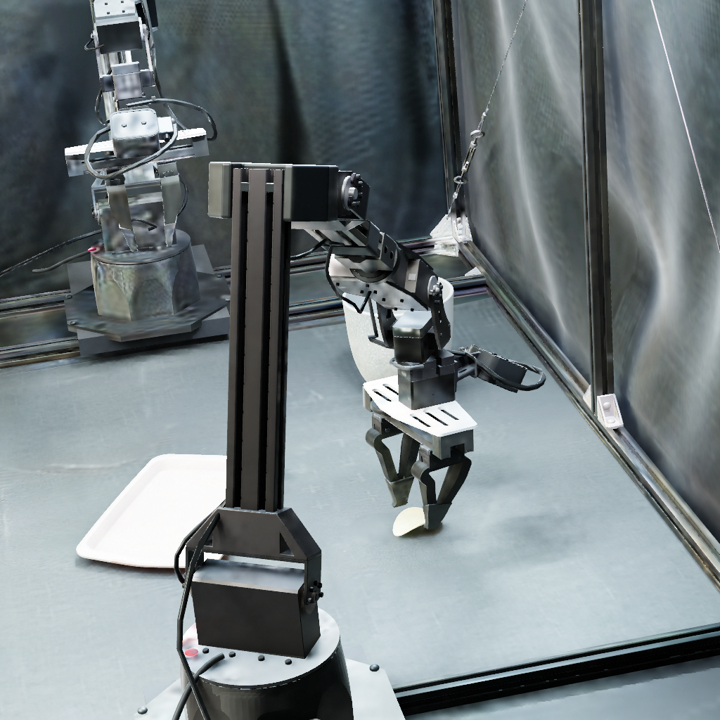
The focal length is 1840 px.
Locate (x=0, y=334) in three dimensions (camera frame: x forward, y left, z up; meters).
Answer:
(2.330, 0.456, 0.033)

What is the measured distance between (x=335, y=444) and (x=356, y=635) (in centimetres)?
38.1

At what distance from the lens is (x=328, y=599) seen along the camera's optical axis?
5.488 ft

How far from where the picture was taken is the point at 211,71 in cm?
240.8

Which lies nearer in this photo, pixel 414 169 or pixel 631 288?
pixel 631 288

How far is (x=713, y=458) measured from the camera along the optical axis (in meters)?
1.685

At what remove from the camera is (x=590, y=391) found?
193.9 cm

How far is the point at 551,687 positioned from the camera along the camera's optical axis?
4.977 feet

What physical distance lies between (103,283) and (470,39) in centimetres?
55.5

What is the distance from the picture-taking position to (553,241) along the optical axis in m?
2.093

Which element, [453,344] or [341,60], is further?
[341,60]

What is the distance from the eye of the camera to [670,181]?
1.699m

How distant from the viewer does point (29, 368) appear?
2220mm

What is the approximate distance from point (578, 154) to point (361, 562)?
0.559 meters

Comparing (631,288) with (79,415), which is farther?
(79,415)

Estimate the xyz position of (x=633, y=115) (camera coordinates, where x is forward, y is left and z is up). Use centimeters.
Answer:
(176.6, -26.3, 23.5)

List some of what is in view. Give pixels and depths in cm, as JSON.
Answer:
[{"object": "chip", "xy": [404, 520], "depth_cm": 177.9}]

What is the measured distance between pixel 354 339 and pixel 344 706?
2.265 feet
